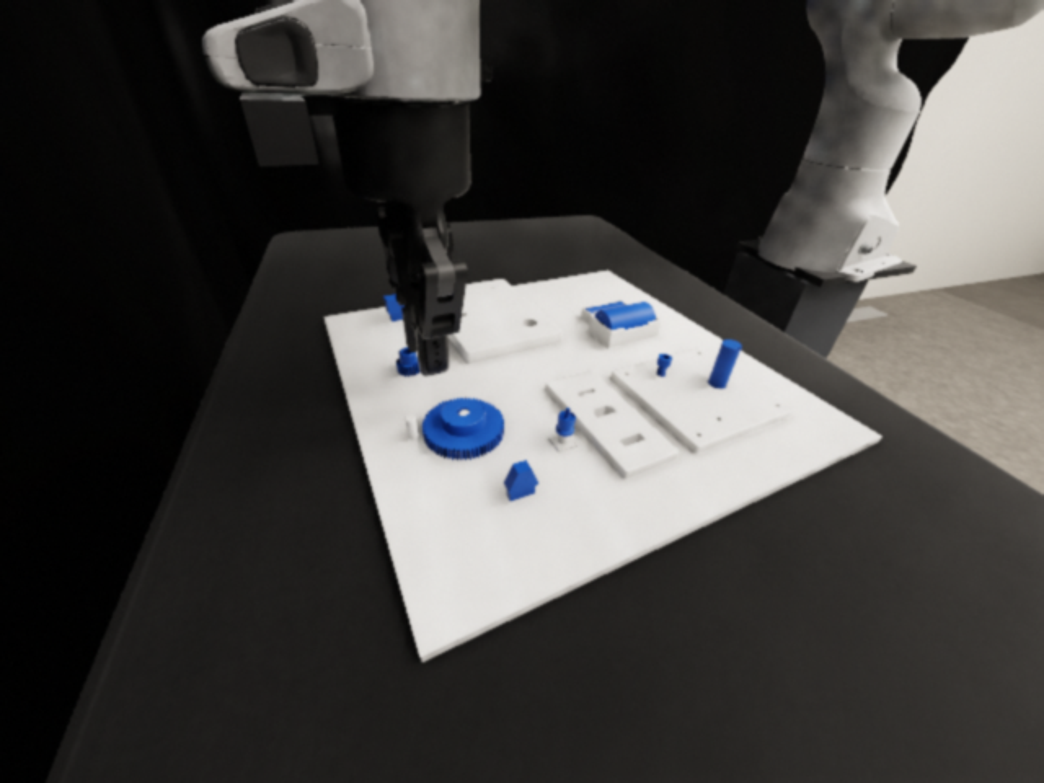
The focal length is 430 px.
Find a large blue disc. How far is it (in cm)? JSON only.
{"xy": [483, 424], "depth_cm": 32.8}
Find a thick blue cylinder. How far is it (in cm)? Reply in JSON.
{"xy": [640, 310], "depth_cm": 45.3}
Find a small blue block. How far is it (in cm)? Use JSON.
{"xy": [519, 473], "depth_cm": 27.1}
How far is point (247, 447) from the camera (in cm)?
32.5
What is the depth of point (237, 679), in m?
0.205
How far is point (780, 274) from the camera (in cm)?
67.1
